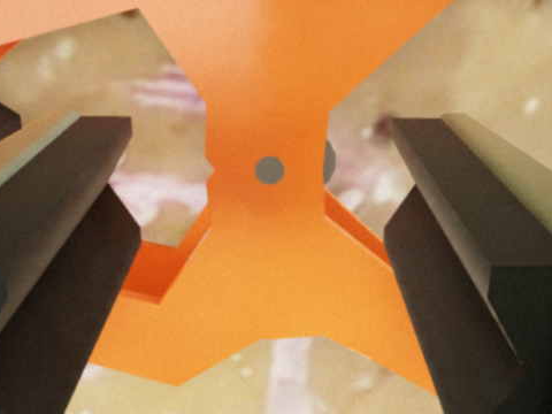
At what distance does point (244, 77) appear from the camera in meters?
0.105

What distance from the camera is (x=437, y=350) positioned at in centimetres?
7.1

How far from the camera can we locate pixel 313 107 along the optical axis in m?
0.108

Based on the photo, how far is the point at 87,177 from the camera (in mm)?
76

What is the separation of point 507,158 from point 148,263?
88mm

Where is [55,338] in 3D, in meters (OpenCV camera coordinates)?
(-0.024, 0.014, 0.070)

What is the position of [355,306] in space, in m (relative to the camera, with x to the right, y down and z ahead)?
(0.016, 0.019, 0.125)

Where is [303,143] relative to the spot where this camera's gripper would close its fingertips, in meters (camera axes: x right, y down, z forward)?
(0.007, -0.007, 0.008)

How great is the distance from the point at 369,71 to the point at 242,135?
24 mm

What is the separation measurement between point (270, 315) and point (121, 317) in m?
0.028

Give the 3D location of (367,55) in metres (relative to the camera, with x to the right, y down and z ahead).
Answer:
(0.015, -0.025, 0.107)

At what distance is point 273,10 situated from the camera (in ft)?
0.332

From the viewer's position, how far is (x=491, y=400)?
0.192 feet

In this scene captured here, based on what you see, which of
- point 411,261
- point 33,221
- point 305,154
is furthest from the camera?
point 305,154

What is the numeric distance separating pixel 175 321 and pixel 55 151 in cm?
5.1

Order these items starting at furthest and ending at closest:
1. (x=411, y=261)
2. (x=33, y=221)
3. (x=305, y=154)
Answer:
(x=305, y=154), (x=411, y=261), (x=33, y=221)

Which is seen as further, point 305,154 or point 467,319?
point 305,154

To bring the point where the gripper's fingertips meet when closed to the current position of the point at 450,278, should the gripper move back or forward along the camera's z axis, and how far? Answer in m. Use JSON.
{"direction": "back", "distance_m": 0.026}

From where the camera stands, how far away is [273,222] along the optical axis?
0.377ft

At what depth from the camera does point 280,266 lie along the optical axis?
118 mm

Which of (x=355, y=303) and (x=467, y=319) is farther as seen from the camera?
(x=355, y=303)

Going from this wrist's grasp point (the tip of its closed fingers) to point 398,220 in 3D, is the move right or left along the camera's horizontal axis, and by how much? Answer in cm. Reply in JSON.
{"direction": "right", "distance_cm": 2.1}

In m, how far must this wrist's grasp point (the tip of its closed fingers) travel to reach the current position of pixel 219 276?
0.025

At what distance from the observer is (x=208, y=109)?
0.351 feet
